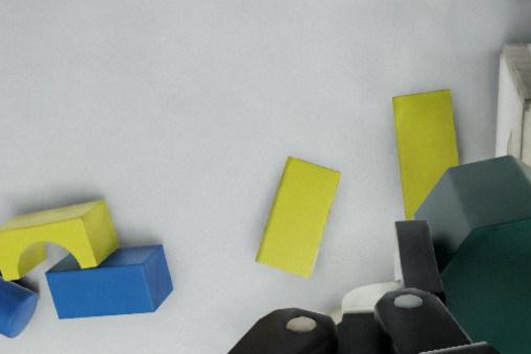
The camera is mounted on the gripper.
Q1. Left or right of the claw is the blue cylinder block located at (1,299)?
A1. left

Q2. Quick sanity check: is the yellow block located at (310,191) closer than 430 millimetres to the end effector tips? (Y/N)
A2. Y

Q3. How far laterally do the gripper fingers have to travel to be aligned with the yellow arch block located at (66,230) in millimeters? Don't use digits.
A3. one hundred ninety millimetres left

Q4. Work out how far the gripper fingertips are from the blue long block located at (144,279). [millimeters] Don't use digits.
A4. two hundred seventy-four millimetres

Q5. find the forward offset of the blue cylinder block located at (1,299) from the fingertips along the approach axis
[millimeters] Don't use digits.
A5. two hundred twenty millimetres

Q6. Let me know the depth of the yellow arch block located at (66,230). [millimeters] Don't use digits.
A6. four hundred two millimetres

